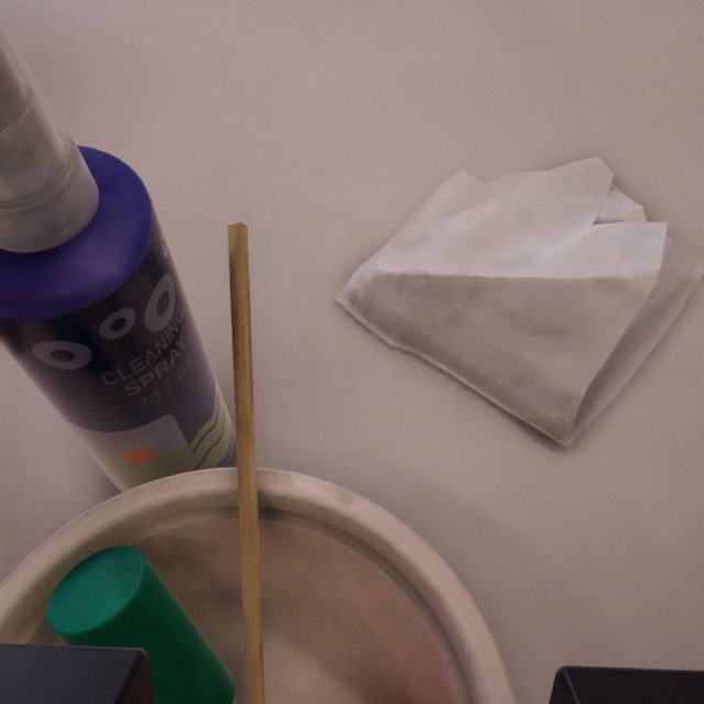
> Is the gap between the camera and the spot at (x=146, y=42) smaller than 67 centimeters? Write 1 for yes and 0 for no.
1
> How far is the white napkin at (x=462, y=271) located from the wooden chopstick at (x=255, y=653) (centimeters)?
around 16.8 centimeters
> What's the camera's distance to the wooden chopstick at (x=255, y=653) (centimeters)?
around 21.3 centimeters
> What depth does the camera see the white napkin at (x=462, y=271) at (centimeters)?
around 31.0 centimeters
> Check if the spot at (x=122, y=458) is closer to camera than the spot at (x=155, y=673). Write 1 for yes and 0 for no.
0
> What's the distance between the spot at (x=202, y=410) and the spot at (x=636, y=531) (centimeters)?
around 16.3 centimeters
